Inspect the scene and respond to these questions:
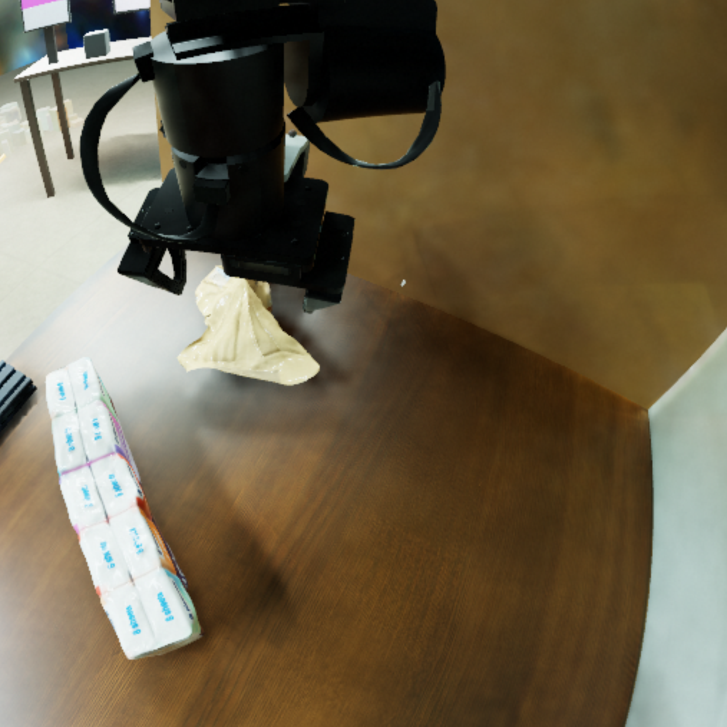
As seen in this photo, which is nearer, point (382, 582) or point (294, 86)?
point (294, 86)

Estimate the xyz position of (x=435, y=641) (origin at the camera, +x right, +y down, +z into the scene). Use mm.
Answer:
(72, 240, 320)

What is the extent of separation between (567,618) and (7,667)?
526mm

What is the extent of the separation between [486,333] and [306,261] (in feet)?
1.341

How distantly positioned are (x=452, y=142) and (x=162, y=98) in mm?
355

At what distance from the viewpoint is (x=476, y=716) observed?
280 millimetres

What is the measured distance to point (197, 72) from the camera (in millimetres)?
125

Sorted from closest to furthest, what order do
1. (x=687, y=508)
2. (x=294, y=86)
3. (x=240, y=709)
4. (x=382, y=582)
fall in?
(x=294, y=86), (x=240, y=709), (x=382, y=582), (x=687, y=508)

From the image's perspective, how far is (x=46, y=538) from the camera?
290 mm

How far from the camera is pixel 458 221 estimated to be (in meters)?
0.484

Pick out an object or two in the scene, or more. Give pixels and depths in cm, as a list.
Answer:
- beige crumpled bag (237, 323): 42.6 cm

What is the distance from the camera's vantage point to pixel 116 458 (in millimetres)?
294

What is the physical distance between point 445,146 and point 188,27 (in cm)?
35.5

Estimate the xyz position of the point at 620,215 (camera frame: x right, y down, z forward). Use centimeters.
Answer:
(28.9, -16.1, 40.3)

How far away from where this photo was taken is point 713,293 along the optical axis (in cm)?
40.7

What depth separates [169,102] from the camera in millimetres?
138

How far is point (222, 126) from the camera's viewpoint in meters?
0.150

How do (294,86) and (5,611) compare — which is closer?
(294,86)
